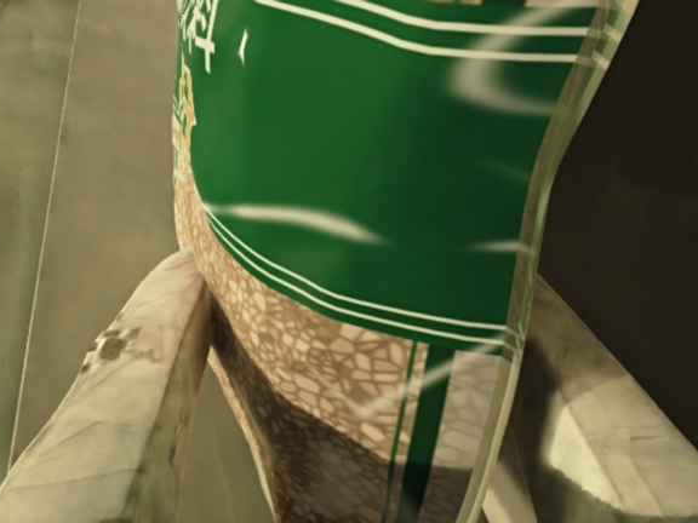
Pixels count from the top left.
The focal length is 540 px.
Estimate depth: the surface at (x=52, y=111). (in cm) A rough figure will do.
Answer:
Around 30 cm.
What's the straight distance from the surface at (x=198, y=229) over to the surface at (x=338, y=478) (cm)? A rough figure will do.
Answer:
Around 5 cm.
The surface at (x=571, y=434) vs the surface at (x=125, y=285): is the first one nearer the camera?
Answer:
Yes.
